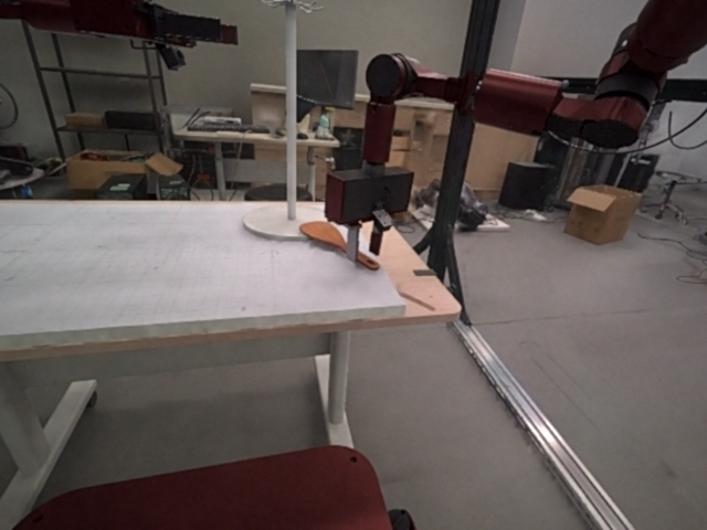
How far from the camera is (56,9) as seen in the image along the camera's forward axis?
0.501 m

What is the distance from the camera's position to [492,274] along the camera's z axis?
2.107 metres

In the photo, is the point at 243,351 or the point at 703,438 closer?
the point at 243,351

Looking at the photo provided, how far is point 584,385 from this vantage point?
1329 millimetres

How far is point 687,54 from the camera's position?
0.352 m

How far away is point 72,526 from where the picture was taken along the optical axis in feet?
1.800

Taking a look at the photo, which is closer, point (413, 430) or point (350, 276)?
point (350, 276)

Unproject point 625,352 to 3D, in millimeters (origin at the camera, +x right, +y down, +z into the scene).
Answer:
(1183, 381, 1519)

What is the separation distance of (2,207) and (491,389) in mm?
1443

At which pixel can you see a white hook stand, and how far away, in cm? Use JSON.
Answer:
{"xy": [281, 218], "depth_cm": 83.0}

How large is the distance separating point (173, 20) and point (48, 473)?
1015 mm

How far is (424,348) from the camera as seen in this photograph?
1474 millimetres

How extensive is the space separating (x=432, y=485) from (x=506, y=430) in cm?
32.9

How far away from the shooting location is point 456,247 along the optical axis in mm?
2426

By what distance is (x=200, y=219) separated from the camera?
824 millimetres

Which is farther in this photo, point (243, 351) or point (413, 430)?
point (413, 430)

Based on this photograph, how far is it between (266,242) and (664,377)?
1639mm

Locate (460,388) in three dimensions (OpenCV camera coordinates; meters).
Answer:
(0.385, 0.442, 1.288)

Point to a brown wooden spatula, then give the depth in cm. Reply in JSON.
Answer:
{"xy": [322, 229], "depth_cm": 77.4}
